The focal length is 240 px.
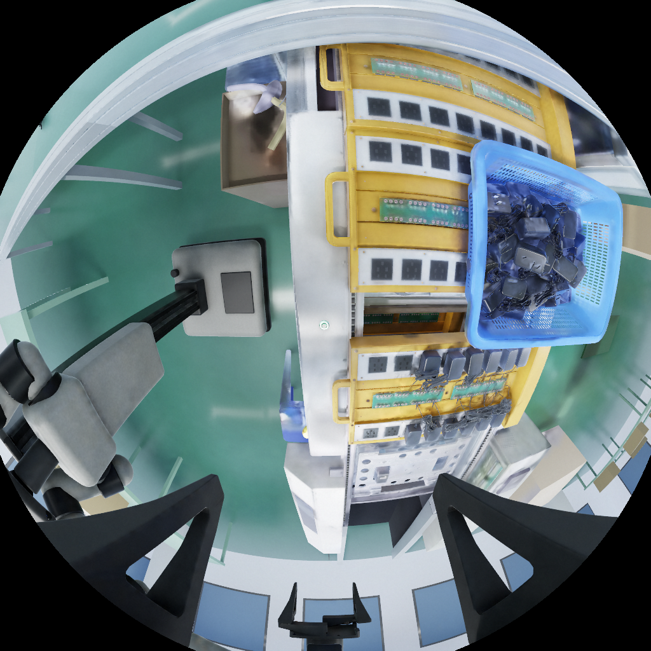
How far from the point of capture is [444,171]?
342 mm

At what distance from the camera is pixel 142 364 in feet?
1.554

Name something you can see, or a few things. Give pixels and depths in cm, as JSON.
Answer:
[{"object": "black power adapter", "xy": [495, 255], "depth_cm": 31.9}, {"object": "blue basket", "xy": [501, 288], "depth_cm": 33.7}, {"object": "metal plate", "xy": [423, 461], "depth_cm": 77.8}, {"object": "filled yellow test board", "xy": [413, 398], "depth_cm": 54.3}]

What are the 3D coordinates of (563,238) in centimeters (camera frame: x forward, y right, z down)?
(28.8, 47.2, -17.3)

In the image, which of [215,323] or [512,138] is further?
[215,323]

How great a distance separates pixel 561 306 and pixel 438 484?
627mm

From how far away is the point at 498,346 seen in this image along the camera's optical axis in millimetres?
338

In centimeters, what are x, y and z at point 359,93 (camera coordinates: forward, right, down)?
(27.5, 5.9, -40.0)

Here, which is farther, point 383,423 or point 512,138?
point 383,423

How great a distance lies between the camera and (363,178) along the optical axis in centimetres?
36.4

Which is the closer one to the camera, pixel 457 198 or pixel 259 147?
pixel 457 198

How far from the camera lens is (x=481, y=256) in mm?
290

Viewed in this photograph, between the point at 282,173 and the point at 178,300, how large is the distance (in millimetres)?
637

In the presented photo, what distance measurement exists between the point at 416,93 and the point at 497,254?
33.6cm

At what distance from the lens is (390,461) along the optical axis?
2.517 ft

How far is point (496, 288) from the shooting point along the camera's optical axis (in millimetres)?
342

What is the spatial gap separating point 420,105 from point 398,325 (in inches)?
31.46

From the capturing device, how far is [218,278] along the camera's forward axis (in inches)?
40.58
